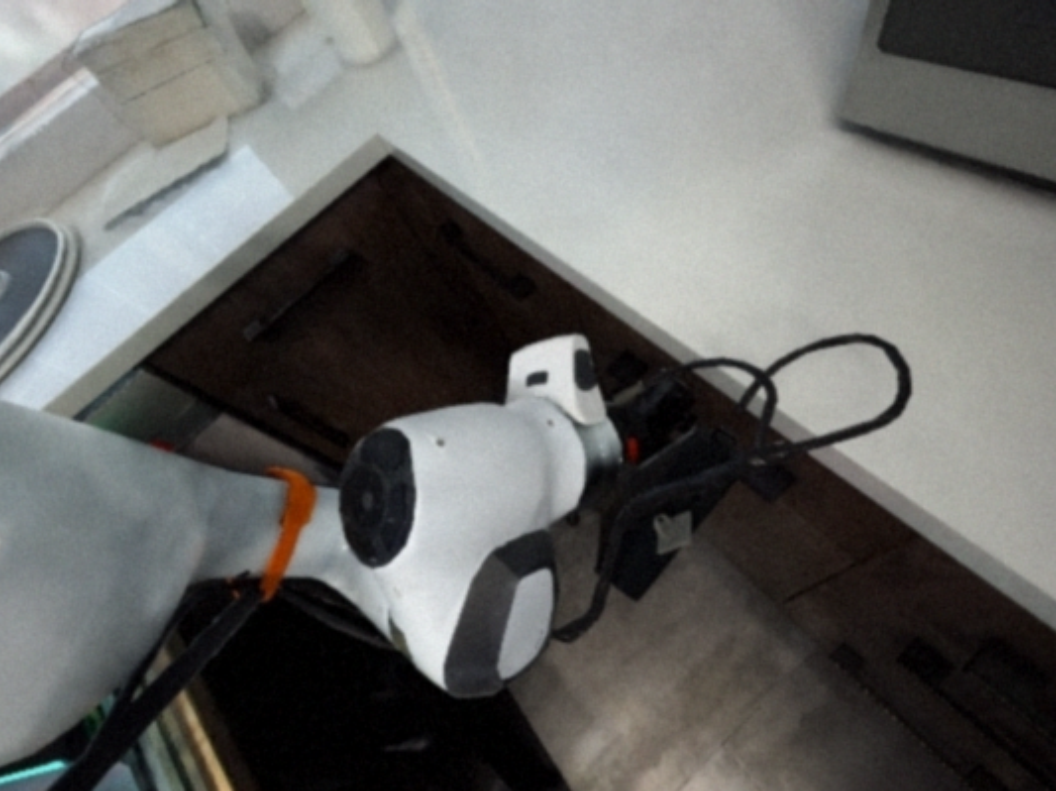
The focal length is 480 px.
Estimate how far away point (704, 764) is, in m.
0.96
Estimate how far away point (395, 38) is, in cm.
84.5
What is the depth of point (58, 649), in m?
0.13
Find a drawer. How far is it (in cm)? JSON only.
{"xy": [948, 750], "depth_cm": 71.2}
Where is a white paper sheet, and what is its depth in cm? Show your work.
Position in the image: (173, 157)
Opposite edges: (105, 204), (227, 126)
Size in pixels = sqrt((227 - 105)^2 + (204 - 126)^2) = 145 px
Physical size: about 28.4 cm
Depth = focal length * physical size / size in pixels = 480 * 28.4 / 145 = 94.0 cm
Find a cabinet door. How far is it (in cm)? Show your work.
Position in the image: (373, 353)
Opposite edges: (306, 443), (463, 309)
Size in pixels = sqrt((463 - 306)^2 + (443 - 309)^2) = 206 px
Physical size: about 45.4 cm
Depth = focal length * physical size / size in pixels = 480 * 45.4 / 206 = 105.8 cm
